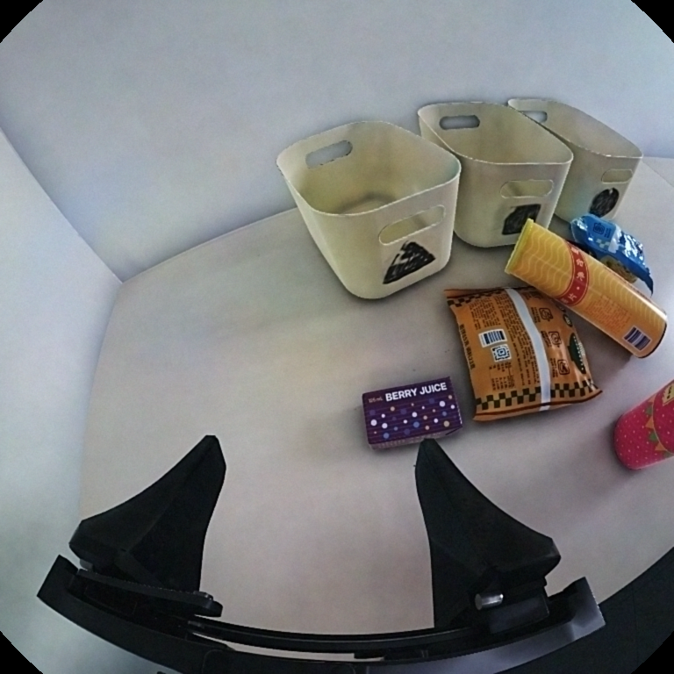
The purple juice box @ (383,412) and the cream bin @ (350,200): which is further from the camera? Reply in plain English.
The cream bin, by depth.
Seen from the camera, which is farther off, the orange chips can @ (599,283) or the surface at (361,196)? Reply in plain English.
The surface at (361,196) sits farther back.
Of the surface at (301,50) and the orange snack bag @ (527,377), which lies nearer to the camera? Reply in plain English.
Going with the orange snack bag @ (527,377).
What distance separates the surface at (498,146) from the camera in inches? Roughly is fine. Reply in plain English.
Roughly 17 inches.
